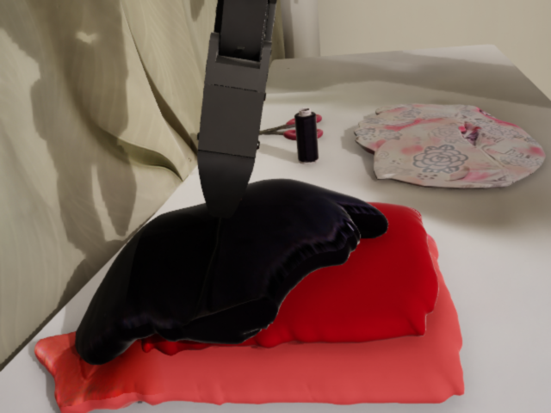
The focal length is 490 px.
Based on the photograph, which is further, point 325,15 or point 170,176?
point 325,15

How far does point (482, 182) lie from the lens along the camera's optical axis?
0.450 meters

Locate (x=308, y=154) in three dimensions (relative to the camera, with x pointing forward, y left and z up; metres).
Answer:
(0.538, -0.036, 0.057)

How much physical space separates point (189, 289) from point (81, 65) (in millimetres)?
277

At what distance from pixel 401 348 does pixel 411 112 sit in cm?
43.1

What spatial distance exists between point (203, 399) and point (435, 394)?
11.3 centimetres

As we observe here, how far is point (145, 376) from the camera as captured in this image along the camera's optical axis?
0.257 m

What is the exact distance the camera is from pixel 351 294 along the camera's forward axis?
0.876 ft

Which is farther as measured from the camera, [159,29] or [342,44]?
[342,44]

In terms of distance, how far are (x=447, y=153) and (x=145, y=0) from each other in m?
0.359

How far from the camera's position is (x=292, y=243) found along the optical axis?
26.0cm

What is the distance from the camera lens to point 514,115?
62.1 centimetres

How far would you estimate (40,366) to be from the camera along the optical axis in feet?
0.995

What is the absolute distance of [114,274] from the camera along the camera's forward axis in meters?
0.296

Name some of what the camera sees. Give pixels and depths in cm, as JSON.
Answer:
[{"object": "black thread spool", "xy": [311, 157], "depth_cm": 54.0}, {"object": "pink handled scissors", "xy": [291, 136], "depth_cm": 61.6}, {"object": "black folded shirt", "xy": [227, 298], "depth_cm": 23.8}]

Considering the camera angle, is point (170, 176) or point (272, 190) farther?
point (170, 176)

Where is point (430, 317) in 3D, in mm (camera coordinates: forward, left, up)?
(268, -85, -60)

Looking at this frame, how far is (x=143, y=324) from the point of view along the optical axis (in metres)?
0.256
